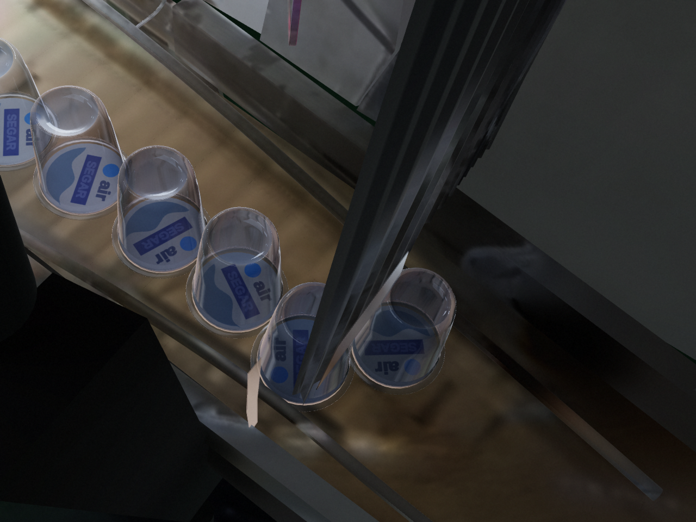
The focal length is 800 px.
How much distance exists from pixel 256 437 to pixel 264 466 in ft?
0.063

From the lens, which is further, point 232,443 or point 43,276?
point 43,276

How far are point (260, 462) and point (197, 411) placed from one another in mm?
53

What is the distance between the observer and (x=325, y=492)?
511mm

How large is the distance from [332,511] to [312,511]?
0.015 meters

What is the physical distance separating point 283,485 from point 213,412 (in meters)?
0.066

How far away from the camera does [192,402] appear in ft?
1.723

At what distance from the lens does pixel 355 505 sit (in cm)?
51.0

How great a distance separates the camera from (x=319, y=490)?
51.2cm

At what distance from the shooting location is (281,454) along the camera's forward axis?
0.518 m

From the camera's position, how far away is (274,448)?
0.519 metres

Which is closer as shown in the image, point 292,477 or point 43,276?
point 292,477

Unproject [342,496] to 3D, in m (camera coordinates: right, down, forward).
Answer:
(-0.004, 0.150, 0.512)

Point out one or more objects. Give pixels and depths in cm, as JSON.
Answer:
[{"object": "clear water cup", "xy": [97, 155], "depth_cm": 55.1}, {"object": "thin pink-edged panel", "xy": [292, 10], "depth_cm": 44.1}]

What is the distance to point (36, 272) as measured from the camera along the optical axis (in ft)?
1.807

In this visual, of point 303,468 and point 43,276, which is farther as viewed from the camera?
point 43,276

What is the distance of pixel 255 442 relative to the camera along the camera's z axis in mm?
519

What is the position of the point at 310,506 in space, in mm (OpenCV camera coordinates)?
(-24, 156, 508)
